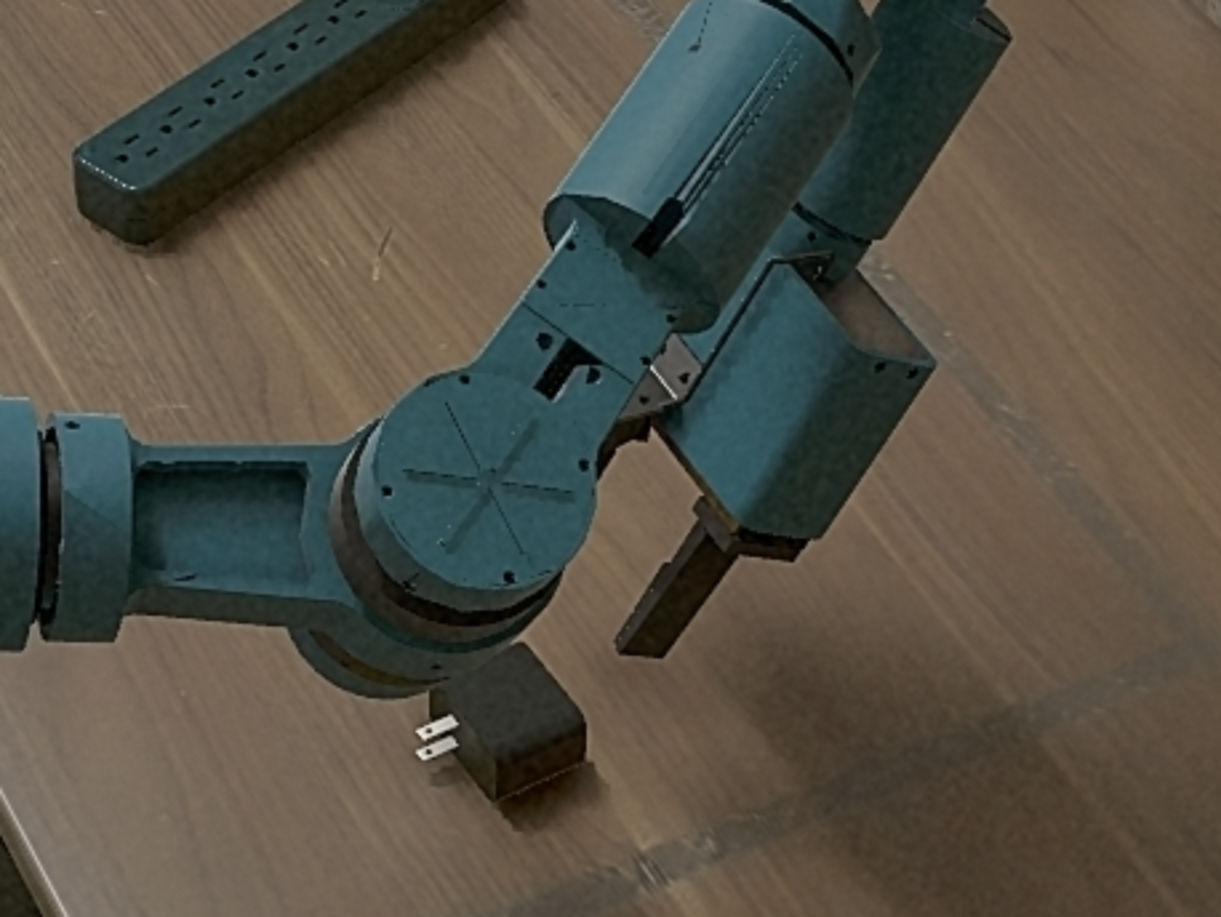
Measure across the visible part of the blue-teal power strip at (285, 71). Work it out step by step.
Physical size ≈ 5.5 cm
Edge pixels: (258, 29), (322, 126)
Size in the image = √((322 − 258)² + (126 − 29)²) = 116 px
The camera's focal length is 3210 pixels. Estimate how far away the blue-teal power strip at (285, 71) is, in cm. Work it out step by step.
Depth = focal length × physical size ÷ size in the image = 3210 × 5.5 ÷ 116 = 152.2 cm
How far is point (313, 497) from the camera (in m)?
1.052
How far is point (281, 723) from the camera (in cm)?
129.5
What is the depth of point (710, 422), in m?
1.196
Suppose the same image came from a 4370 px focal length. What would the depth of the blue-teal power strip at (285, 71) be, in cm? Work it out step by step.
Depth = focal length × physical size ÷ size in the image = 4370 × 5.5 ÷ 116 = 207.2 cm
